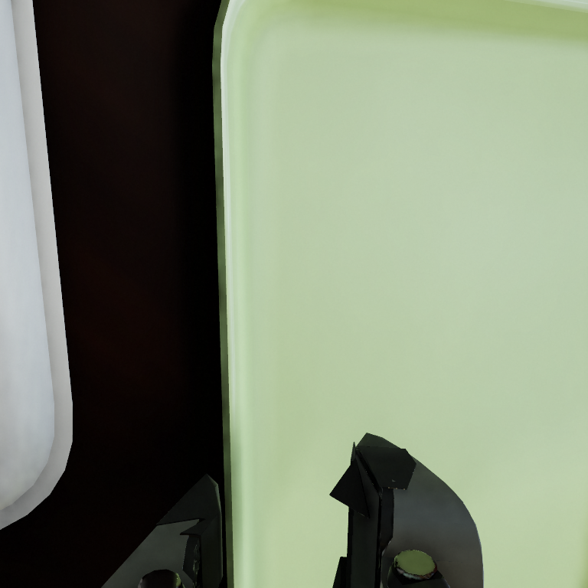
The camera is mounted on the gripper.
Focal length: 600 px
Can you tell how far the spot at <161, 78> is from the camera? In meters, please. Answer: Approximately 0.162 meters.
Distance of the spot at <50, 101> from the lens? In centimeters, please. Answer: Approximately 15.1 centimeters.
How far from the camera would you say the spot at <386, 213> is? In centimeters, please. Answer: Approximately 20.4 centimeters.
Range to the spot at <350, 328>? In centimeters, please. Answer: Approximately 20.7 centimeters.
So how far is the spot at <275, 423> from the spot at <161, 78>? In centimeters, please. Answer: Approximately 11.4 centimeters.
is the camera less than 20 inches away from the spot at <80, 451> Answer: Yep.
